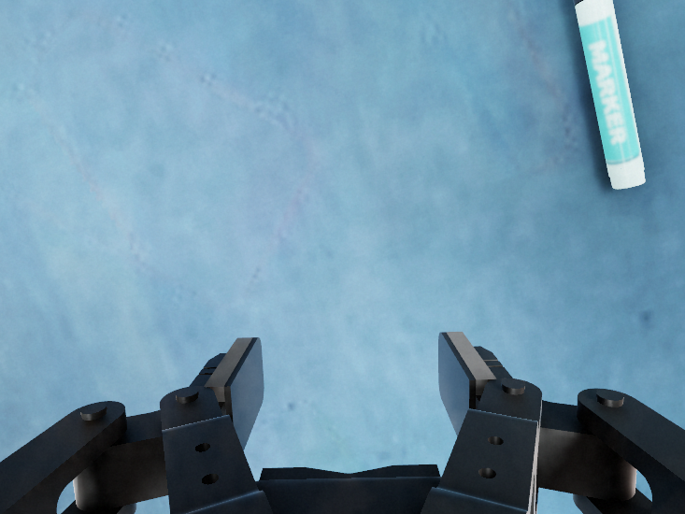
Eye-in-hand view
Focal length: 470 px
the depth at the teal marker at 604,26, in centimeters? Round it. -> Approximately 24 cm.
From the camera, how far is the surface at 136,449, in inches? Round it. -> It's 4 in away.
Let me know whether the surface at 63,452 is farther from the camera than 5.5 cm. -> yep
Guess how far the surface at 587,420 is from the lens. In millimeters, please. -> Depth: 98 mm.
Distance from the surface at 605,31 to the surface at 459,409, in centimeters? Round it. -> The distance is about 22 cm.
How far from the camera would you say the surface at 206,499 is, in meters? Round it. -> The camera is 0.07 m from the surface at 206,499.
